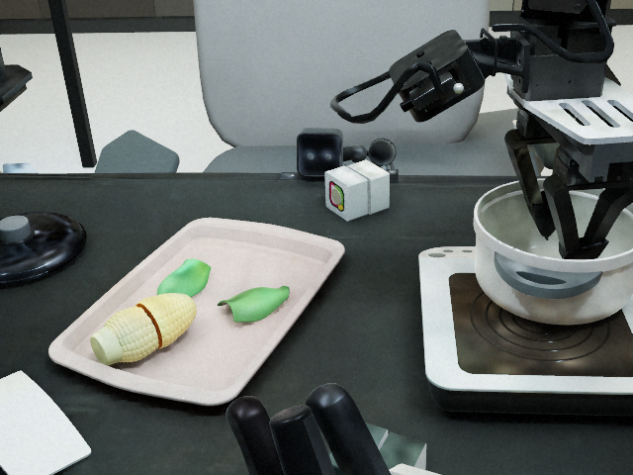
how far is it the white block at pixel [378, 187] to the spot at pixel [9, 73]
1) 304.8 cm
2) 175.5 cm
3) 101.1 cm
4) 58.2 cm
4)

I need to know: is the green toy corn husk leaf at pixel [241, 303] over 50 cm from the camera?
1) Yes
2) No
1)

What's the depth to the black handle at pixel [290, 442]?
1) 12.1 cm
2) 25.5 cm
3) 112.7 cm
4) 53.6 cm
2)

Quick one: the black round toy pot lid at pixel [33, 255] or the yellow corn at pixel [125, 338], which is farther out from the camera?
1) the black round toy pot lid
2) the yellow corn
1)

